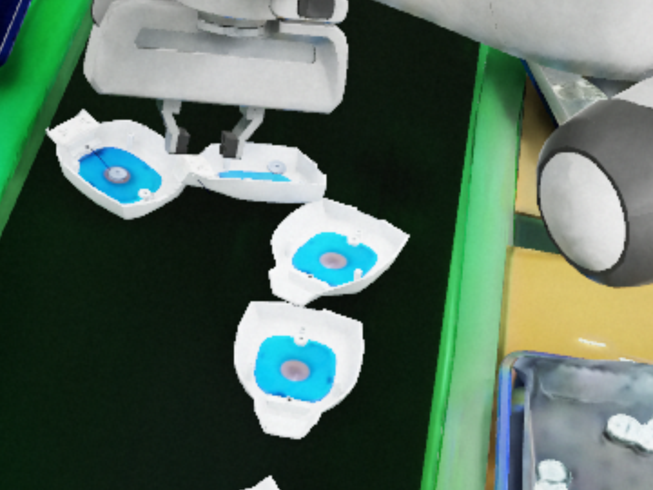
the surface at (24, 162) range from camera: 1.44 metres.
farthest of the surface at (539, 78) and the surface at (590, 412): The surface at (539, 78).
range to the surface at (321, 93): 1.39 metres.
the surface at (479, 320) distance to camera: 1.36 metres.
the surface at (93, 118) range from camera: 1.46 metres.
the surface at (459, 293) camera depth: 1.38 metres.
